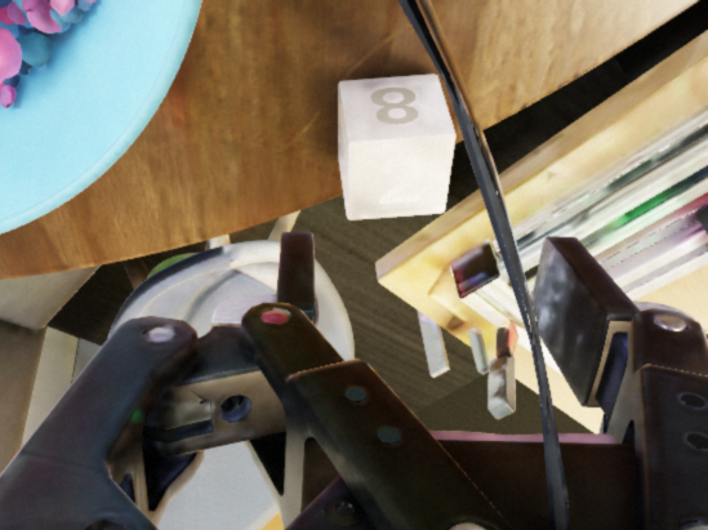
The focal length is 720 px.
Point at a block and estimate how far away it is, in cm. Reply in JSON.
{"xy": [415, 133], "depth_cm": 19.5}
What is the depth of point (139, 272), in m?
1.318
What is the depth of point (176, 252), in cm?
178.6
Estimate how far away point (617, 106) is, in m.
0.501
